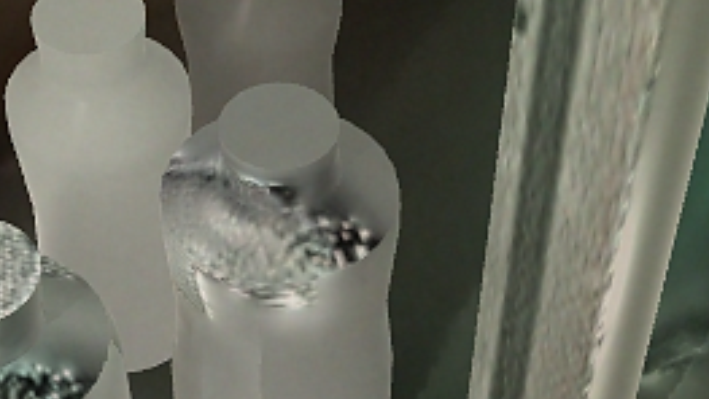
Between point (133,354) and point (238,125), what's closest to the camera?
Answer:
Point (238,125).
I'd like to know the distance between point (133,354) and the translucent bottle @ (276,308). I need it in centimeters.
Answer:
9.0 centimetres.
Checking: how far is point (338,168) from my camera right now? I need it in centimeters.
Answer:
39.1 centimetres.
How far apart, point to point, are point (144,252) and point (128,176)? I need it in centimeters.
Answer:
3.1 centimetres.
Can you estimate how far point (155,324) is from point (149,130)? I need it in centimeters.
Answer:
6.9 centimetres.
